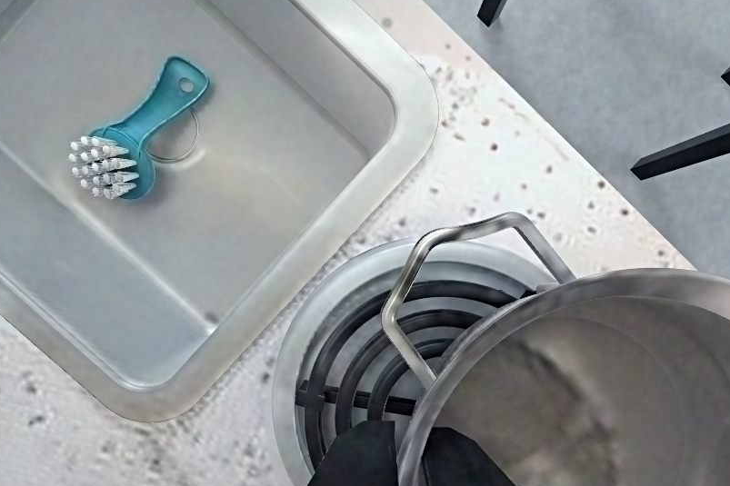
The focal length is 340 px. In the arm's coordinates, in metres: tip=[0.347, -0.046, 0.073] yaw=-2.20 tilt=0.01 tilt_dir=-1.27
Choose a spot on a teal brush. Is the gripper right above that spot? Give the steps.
Teal brush: pixel (111, 163)
Where the gripper would land: (393, 388)
Gap right in the picture ~ -0.143 m
Gap up in the picture ~ 0.100 m
Picture right, in the arm's axes = (cos(yaw), sin(yaw)) = (cos(-2.20), sin(-2.20)) = (-0.589, -0.808)
Picture up, in the arm's axes = (-sin(yaw), cos(yaw)) = (0.808, -0.589)
Move = gap right * picture right + gap up * picture up = -0.143 * (-0.589, -0.808) + 0.100 * (0.808, -0.589) = (0.165, 0.057) m
New position = tip + move = (0.347, -0.046) + (0.165, 0.057) = (0.512, 0.011) m
Distance to move = sqrt(0.165**2 + 0.057**2) = 0.175 m
Lined up (within 0.02 m)? 0.175 >= 0.02, so no
